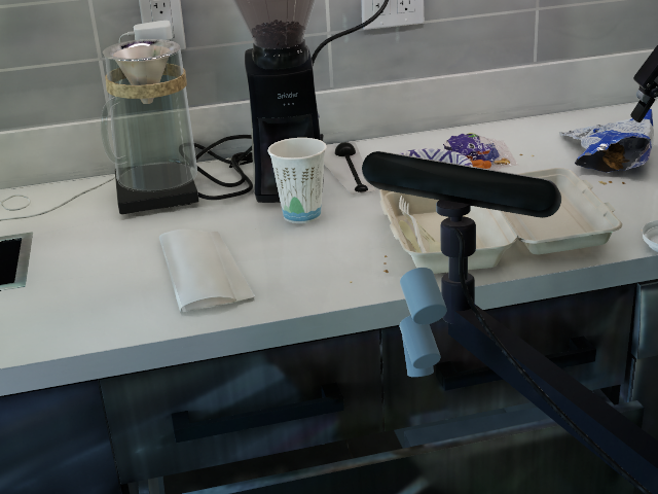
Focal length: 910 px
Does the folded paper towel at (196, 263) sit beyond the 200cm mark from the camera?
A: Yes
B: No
B
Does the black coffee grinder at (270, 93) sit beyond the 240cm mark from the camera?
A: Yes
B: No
B
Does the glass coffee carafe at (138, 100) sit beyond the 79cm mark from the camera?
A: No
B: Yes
B
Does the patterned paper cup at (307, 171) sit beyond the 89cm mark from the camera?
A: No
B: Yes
B
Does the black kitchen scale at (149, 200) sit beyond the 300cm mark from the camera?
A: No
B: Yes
A
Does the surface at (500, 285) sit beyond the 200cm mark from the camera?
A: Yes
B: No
B
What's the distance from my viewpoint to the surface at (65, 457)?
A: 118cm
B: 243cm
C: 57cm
A
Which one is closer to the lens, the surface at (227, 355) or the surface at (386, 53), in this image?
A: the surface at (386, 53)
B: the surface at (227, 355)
B
